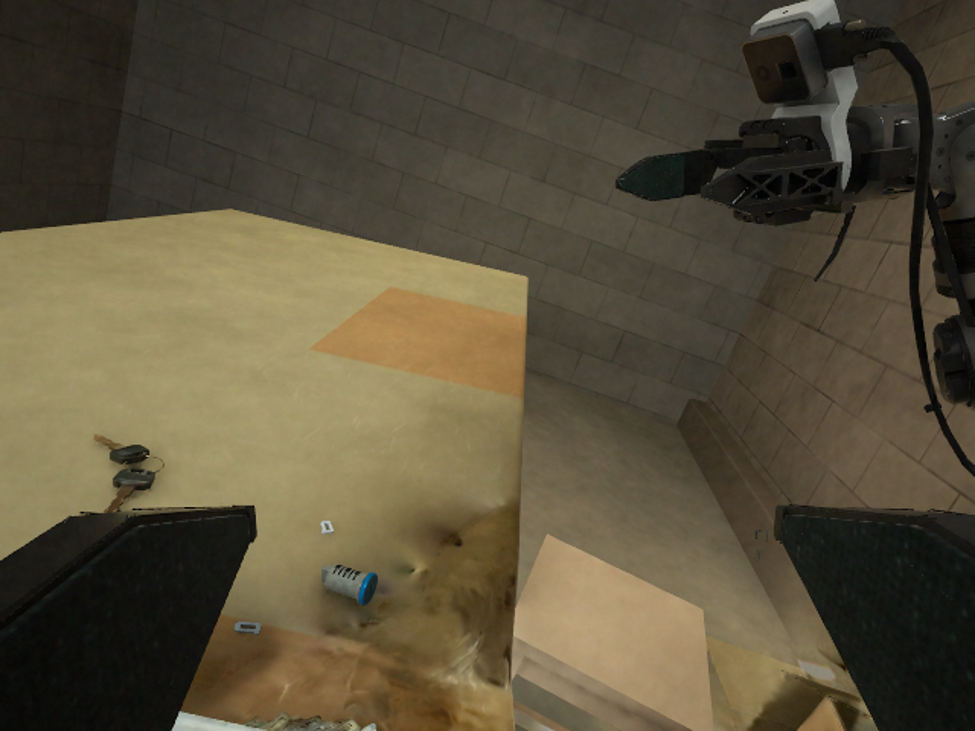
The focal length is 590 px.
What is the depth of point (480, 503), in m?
0.430
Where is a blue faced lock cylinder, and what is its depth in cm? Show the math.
Position in the image: (361, 587)
Edges: (321, 577), (375, 590)
Size in the image = √((375 - 321)² + (590 - 577)²) = 56 px
True size ≈ 3.0 cm
Depth = focal length × true size / size in the image = 590 × 3.0 / 56 = 31.6 cm
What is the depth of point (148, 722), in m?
0.065
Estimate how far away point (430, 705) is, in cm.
26.3
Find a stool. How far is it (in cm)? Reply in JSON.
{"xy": [610, 623], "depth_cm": 88.7}
